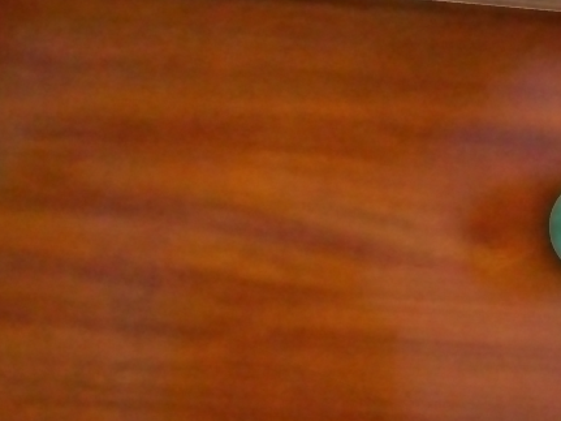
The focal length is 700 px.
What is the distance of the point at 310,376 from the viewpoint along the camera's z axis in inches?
6.55

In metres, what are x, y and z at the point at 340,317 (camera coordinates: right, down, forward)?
(0.015, 0.026, 0.168)

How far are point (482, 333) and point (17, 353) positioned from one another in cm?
11.0

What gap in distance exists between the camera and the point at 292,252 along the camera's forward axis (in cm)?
17.0

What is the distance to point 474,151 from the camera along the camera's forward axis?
172mm

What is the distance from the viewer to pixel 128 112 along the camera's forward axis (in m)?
0.173

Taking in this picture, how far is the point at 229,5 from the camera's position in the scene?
17.6 cm

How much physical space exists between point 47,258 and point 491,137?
112mm

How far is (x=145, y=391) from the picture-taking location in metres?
0.166

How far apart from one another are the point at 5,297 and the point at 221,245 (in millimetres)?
51

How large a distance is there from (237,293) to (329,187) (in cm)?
3.4

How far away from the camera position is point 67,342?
168mm

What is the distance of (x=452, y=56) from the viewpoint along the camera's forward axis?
175 millimetres

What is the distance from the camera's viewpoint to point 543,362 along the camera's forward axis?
0.547ft

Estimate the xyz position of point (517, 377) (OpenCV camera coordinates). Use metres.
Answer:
(0.058, 0.041, 0.166)

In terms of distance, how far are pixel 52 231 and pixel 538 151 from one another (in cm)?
12.0

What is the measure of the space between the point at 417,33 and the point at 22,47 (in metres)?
0.096

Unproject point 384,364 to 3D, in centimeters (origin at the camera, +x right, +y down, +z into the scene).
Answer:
(2.5, 3.7, 16.7)
